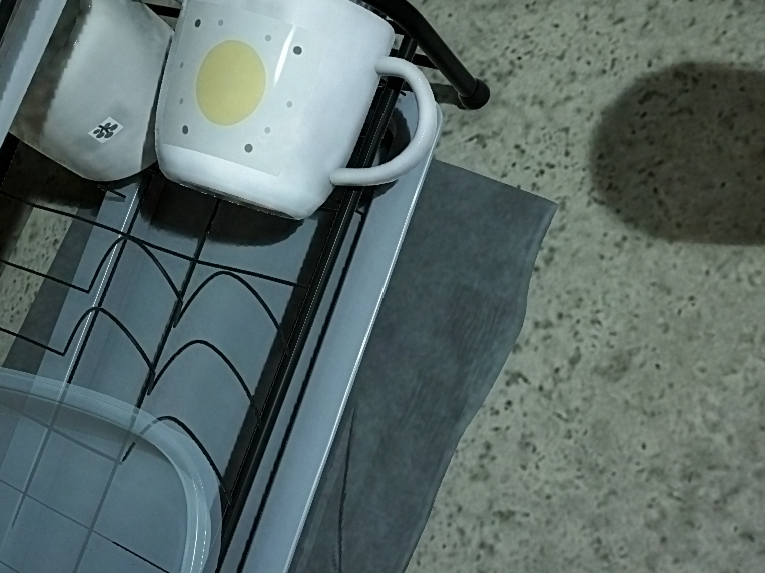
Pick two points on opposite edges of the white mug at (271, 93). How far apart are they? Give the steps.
Actual size ≈ 12.9 cm
Opposite edges: (166, 63), (433, 139)
Apparent size = √((433 − 166)² + (139 − 63)²) = 278 px
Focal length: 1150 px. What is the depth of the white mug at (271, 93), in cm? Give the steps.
Depth = focal length × actual size / apparent size = 1150 × 12.9 / 278 = 53.4 cm
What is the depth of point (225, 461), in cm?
60.4
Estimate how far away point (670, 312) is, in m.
0.550
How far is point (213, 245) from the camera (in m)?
0.647
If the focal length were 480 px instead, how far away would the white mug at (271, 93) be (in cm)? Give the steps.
Depth = focal length × actual size / apparent size = 480 × 12.9 / 278 = 22.3 cm
